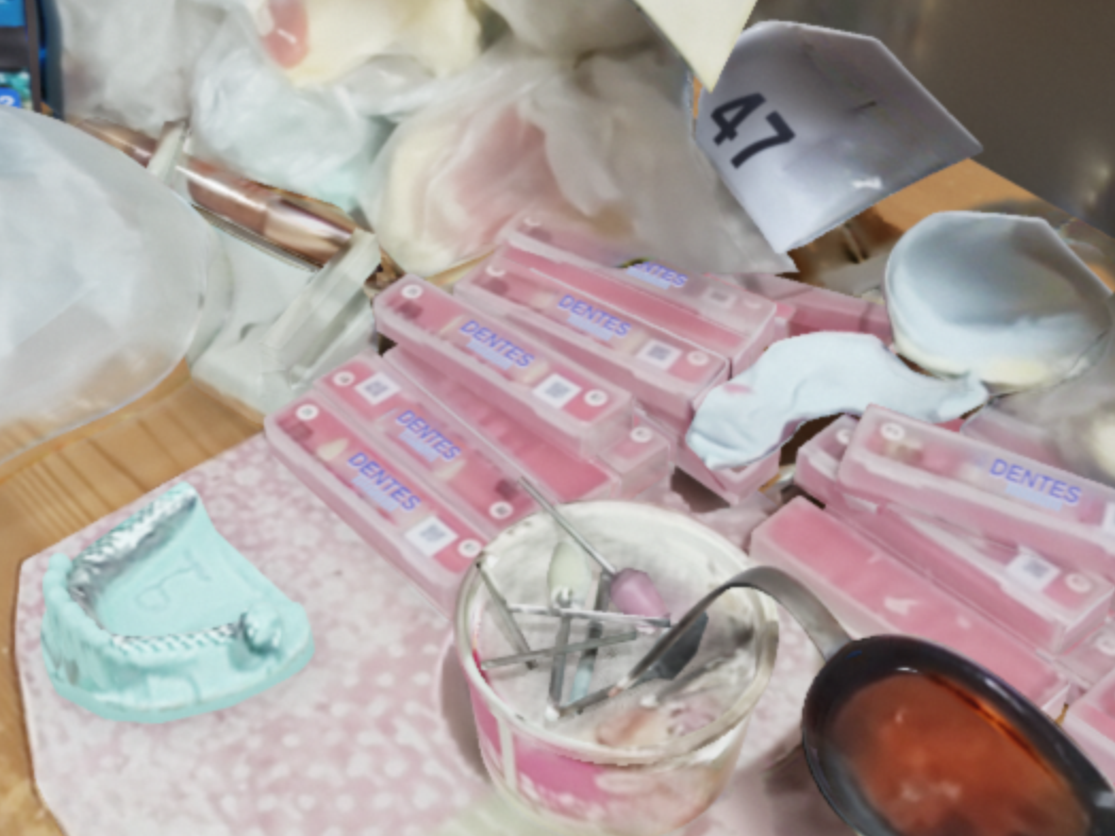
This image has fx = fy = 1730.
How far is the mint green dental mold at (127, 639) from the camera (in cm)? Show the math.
Real span ≈ 6.4 cm
Edges: (51, 683), (255, 567)
Span in pixels = √((255 − 51)² + (683 − 567)²) = 235 px
Distance from the camera = focal length × real span / span in pixels = 1730 × 6.4 / 235 = 47.1 cm
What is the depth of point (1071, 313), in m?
0.500
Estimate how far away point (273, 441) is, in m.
0.530
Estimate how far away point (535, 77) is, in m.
0.576
